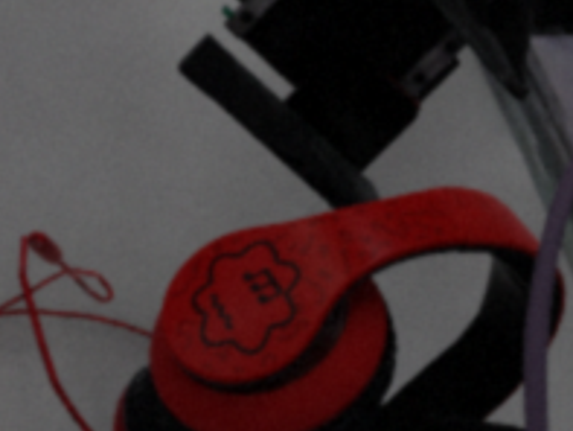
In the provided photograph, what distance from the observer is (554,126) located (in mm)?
1150

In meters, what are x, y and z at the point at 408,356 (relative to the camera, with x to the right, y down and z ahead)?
(0.082, 0.095, 0.961)

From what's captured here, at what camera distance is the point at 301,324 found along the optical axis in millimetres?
490

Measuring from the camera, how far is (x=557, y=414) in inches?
37.15

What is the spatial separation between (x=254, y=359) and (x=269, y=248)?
4.2 cm

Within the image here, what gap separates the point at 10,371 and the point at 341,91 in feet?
1.180

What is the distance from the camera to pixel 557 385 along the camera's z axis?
0.960m

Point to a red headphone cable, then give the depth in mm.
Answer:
[47,248], 600 mm

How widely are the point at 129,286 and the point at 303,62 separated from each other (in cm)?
35.0

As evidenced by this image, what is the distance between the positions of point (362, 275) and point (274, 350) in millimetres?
41

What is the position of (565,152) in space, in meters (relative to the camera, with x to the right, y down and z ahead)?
(0.219, -0.049, 1.131)

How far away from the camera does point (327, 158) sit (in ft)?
2.020

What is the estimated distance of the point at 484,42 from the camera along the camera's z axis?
0.591 m

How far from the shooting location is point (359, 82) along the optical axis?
662 mm

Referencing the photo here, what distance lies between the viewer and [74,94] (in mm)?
1088
